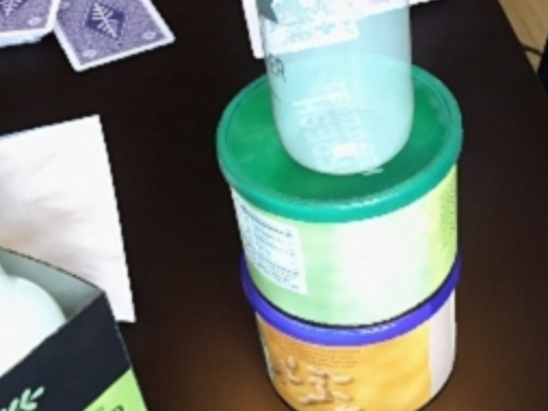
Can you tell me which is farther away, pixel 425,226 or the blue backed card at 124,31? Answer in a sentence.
Between pixel 425,226 and the blue backed card at 124,31, the more distant from the lens is the blue backed card at 124,31.

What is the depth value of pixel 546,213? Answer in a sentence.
By my estimate, pixel 546,213 is 519 mm from the camera.

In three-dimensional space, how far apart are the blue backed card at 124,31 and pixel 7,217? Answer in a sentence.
The segment joining the blue backed card at 124,31 and pixel 7,217 has a length of 170 mm.

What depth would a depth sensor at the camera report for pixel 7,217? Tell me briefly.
The camera sees pixel 7,217 at a depth of 560 mm.

